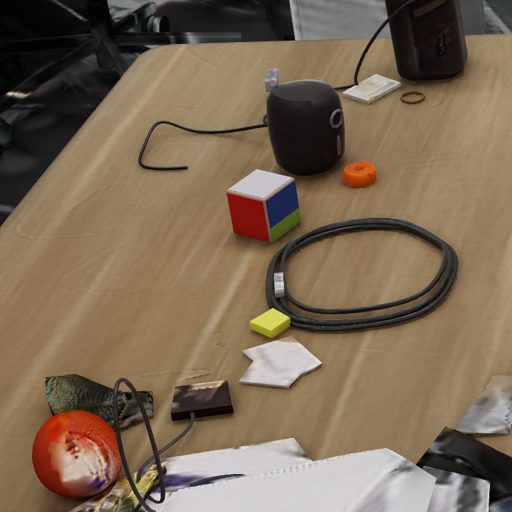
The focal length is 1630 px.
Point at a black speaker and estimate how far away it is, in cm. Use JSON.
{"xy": [303, 127], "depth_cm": 187.0}
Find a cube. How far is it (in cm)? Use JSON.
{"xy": [275, 206], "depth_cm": 177.7}
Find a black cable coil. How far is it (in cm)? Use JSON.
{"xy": [289, 247], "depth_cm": 175.6}
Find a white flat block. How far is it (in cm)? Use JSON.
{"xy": [373, 88], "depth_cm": 208.7}
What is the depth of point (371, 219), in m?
1.783
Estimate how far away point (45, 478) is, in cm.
142.1
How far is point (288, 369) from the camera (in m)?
1.566
